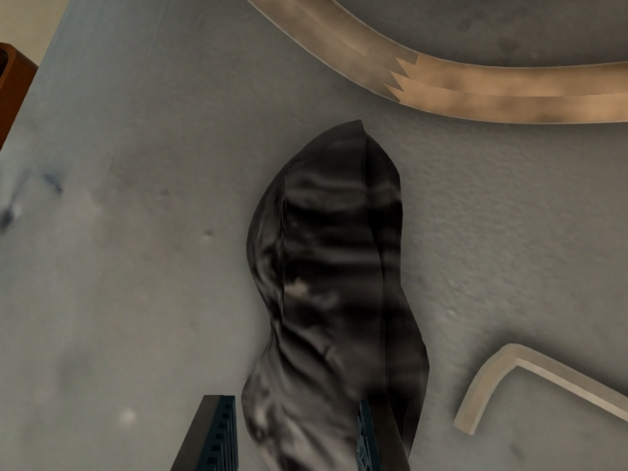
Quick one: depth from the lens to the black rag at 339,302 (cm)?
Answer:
13.4 cm from the camera.
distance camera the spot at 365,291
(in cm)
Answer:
The spot at 365,291 sits about 13.5 cm away.
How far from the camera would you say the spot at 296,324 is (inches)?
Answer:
The camera is 5.6 in from the spot at 296,324.
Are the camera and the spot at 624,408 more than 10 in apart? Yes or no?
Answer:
no
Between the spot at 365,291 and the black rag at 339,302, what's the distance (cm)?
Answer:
Roughly 0.8 cm.
